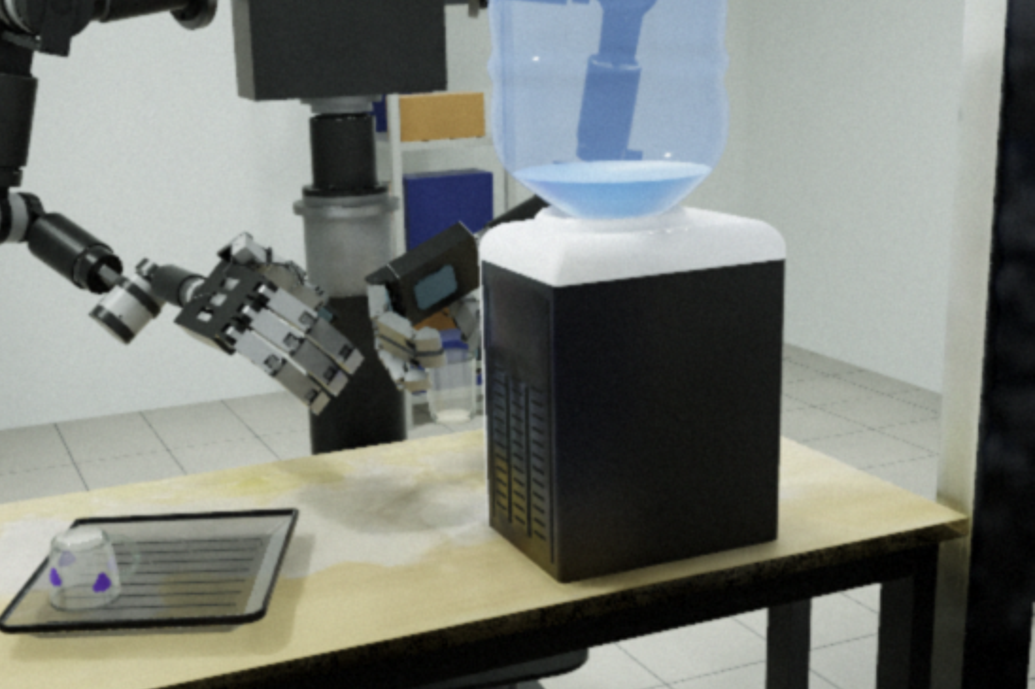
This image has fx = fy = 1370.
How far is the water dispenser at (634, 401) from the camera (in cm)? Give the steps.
Real size ~ 38.1 cm
Opposite edges: (631, 219), (637, 567)
Size in pixels = sqrt((637 - 631)**2 + (567 - 219)**2) = 348 px
Depth = focal length * real size / size in pixels = 1370 * 38.1 / 348 = 150.0 cm
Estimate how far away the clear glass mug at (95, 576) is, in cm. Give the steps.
Real size ~ 8.8 cm
Opposite edges: (95, 526), (95, 609)
Size in pixels = 609 - 526 = 83 px
Depth = focal length * real size / size in pixels = 1370 * 8.8 / 83 = 145.3 cm
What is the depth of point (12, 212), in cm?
193.9
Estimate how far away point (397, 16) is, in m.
1.975
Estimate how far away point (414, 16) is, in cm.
198.2
